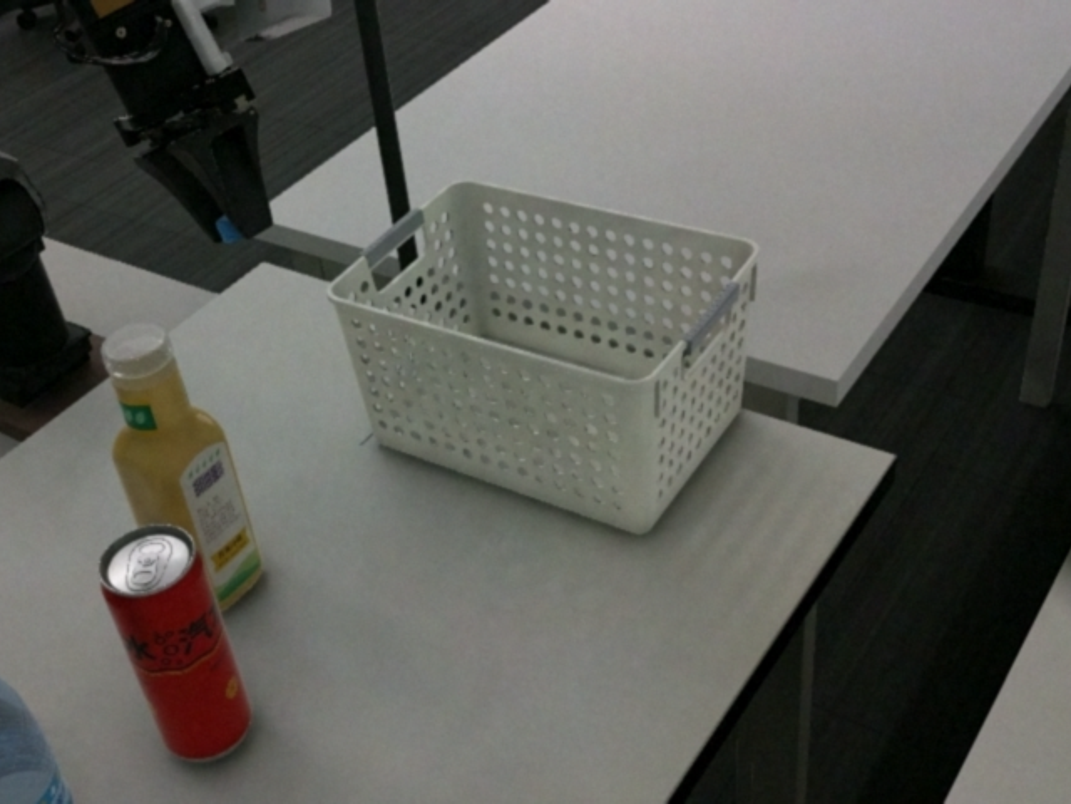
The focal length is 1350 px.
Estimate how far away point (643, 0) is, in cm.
160.7
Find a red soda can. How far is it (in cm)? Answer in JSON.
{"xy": [171, 659], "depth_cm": 74.4}
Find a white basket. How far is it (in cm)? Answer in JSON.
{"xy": [636, 439], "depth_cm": 84.5}
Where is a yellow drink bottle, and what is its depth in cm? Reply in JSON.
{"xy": [199, 479], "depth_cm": 84.1}
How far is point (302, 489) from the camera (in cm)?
99.1
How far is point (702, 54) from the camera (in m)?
1.470
